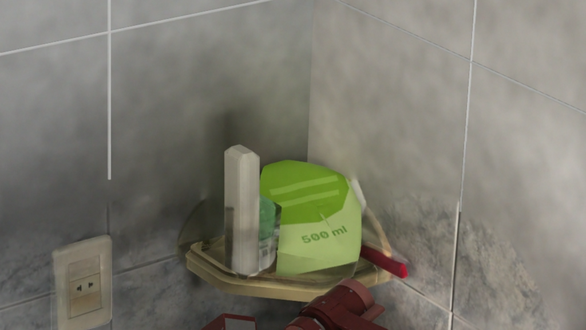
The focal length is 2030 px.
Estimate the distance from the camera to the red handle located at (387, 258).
2.45 meters.
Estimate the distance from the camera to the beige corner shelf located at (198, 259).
2.49 meters.
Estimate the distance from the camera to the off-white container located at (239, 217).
2.40 meters.
